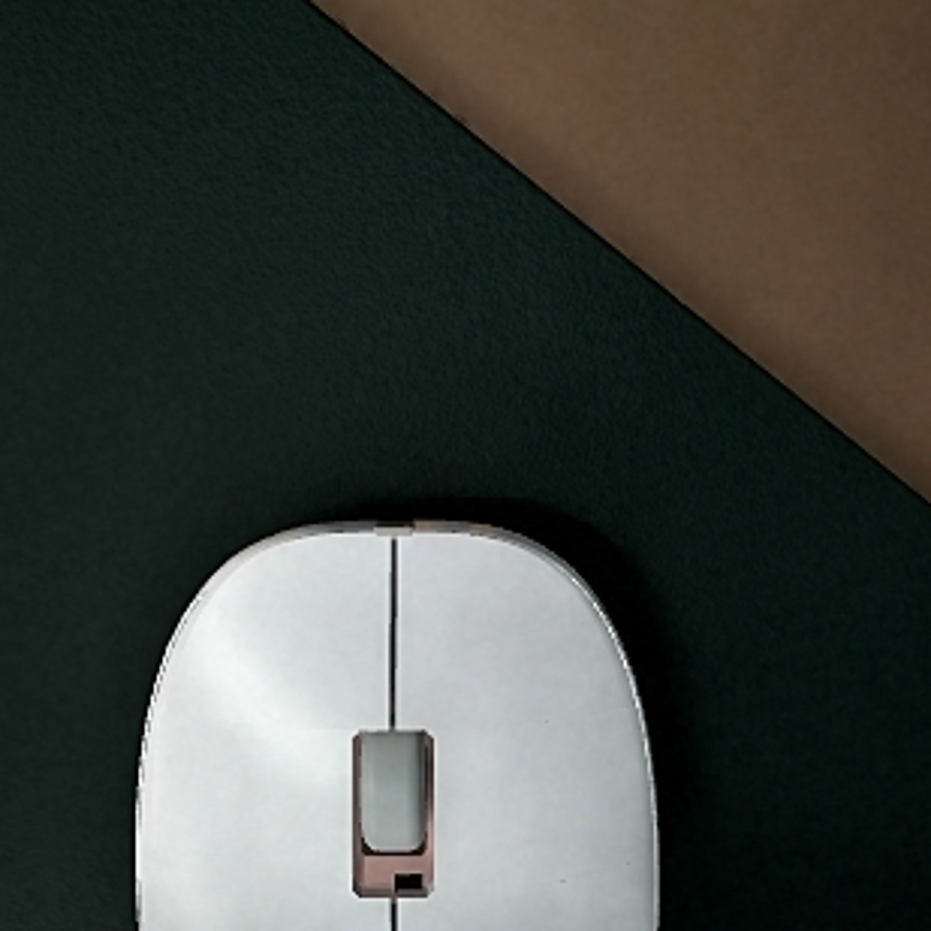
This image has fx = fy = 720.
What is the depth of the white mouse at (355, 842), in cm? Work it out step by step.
Physical size ≈ 5.8 cm
Edges: (136, 842), (659, 842)
Apparent size = 659 - 136 = 523 px
Distance from the camera = focal length × physical size / apparent size = 720 × 5.8 / 523 = 8.0 cm
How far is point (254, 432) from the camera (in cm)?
8.8
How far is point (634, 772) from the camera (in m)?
0.080
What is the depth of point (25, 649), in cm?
9.5
